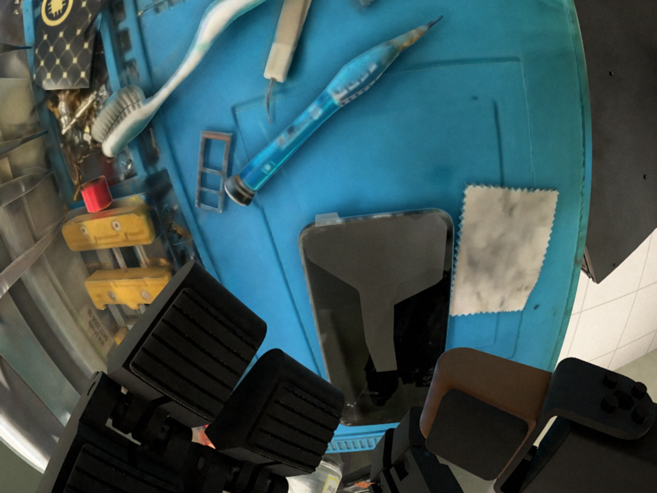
- Let me know the depth of the surface at (247, 356). Answer in a sentence.
- The camera is separated from the surface at (247, 356) by 6.2 cm.
- The blue precision screwdriver at (272, 155) closer than 26 cm to the lens?
- Yes
- Not the pixel distance, the real one: how far is the surface at (46, 190) from the surface at (373, 415)? Answer in a sentence.
- As the crow flies, the surface at (46, 190) to the surface at (373, 415) is 25.9 cm.
- I need the depth offset of the surface at (362, 477) relative to the greyish-white cleaning cloth at (516, 216), please. Answer in a sentence.
- With the greyish-white cleaning cloth at (516, 216) set to zero depth, the surface at (362, 477) sits at 12.6 cm.
- Check the photo: how much farther is the surface at (373, 415) than the black mobile phone at (346, 332)? Answer in a sentence.
- Behind the black mobile phone at (346, 332), at a greater camera distance, sits the surface at (373, 415), by 3.4 cm.
- Find the distance between the surface at (569, 223) and the camera. Answer in a sentence.
- The distance between the lens and the surface at (569, 223) is 14.1 cm.
